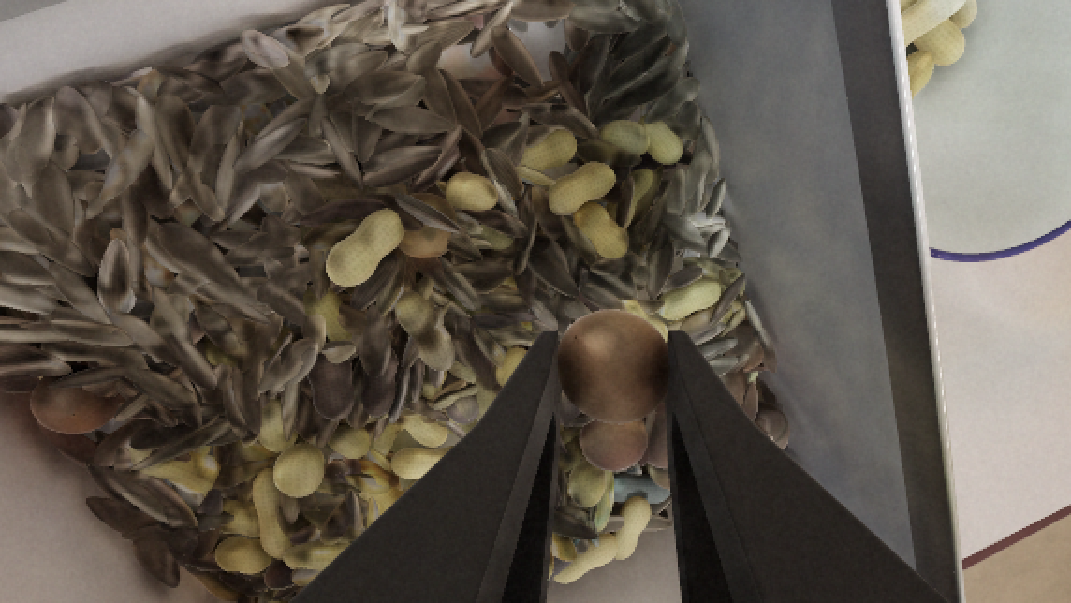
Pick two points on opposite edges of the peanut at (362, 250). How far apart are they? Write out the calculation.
Physical size ≈ 2.5 cm
Edge pixels: (333, 280), (398, 215)
Apparent size = √((398 - 333)² + (280 - 215)²) = 92 px
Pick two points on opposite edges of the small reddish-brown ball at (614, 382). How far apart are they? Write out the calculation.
Physical size ≈ 2.0 cm
Edge pixels: (614, 309), (614, 422)
Apparent size = 422 - 309 = 113 px
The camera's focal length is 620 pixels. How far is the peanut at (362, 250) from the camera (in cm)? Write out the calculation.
Distance from the camera = focal length × physical size / apparent size = 620 × 2.5 / 92 = 16.8 cm
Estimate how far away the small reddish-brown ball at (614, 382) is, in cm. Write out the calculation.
Distance from the camera = focal length × physical size / apparent size = 620 × 2.0 / 113 = 11.0 cm
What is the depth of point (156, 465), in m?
0.182
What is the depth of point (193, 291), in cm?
17.0
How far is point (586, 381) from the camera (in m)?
0.107
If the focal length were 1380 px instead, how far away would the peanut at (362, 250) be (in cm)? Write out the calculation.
Distance from the camera = focal length × physical size / apparent size = 1380 × 2.5 / 92 = 37.5 cm
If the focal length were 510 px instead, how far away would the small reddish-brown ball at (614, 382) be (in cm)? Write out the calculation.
Distance from the camera = focal length × physical size / apparent size = 510 × 2.0 / 113 = 9.0 cm
